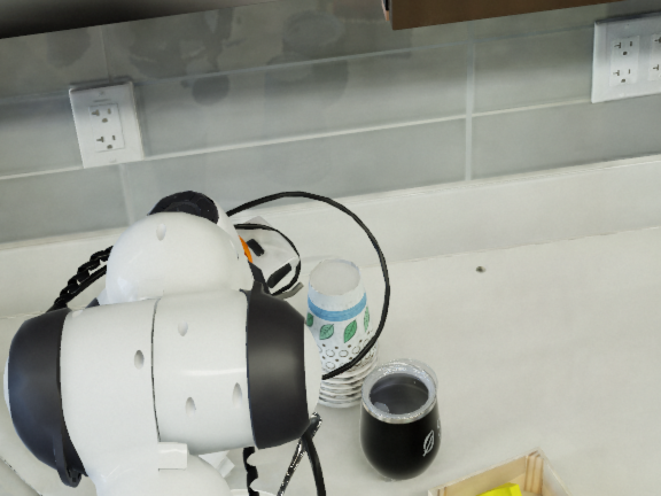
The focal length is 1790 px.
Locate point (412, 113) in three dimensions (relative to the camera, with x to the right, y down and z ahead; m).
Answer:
(0.095, -0.155, 2.064)

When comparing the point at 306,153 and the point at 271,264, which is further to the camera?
the point at 306,153

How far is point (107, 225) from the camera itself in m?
2.111

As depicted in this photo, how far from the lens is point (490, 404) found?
2029mm

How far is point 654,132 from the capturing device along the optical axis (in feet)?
7.021

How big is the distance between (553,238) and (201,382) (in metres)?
1.085

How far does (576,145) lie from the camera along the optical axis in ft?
7.005

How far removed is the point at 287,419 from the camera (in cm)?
121.5

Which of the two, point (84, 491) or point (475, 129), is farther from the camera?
point (475, 129)

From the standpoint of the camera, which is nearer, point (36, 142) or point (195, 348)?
point (195, 348)

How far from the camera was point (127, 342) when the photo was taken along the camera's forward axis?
1.209 metres

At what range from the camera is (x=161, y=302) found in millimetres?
1243

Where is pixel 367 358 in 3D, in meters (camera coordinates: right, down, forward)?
(0.042, 0.124, 2.006)

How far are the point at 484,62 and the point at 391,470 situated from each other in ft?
1.555

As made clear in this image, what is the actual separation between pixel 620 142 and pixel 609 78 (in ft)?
0.356

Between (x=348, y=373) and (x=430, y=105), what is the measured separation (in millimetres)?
325

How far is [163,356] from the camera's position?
120.5 cm
